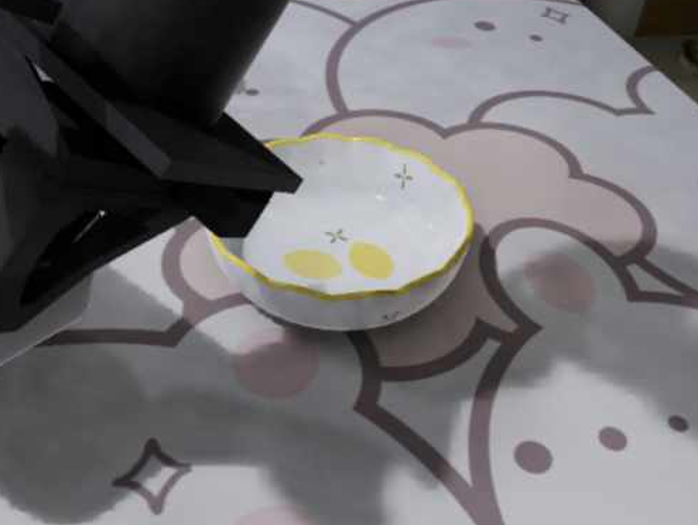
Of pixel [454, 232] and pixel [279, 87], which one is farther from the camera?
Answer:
pixel [279, 87]
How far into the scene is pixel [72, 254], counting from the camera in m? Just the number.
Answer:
0.264
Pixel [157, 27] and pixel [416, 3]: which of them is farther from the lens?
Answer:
pixel [416, 3]
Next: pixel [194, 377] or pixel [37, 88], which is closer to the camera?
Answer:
pixel [37, 88]
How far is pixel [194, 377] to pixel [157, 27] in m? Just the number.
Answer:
0.202
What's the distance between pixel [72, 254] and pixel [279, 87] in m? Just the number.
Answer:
0.353
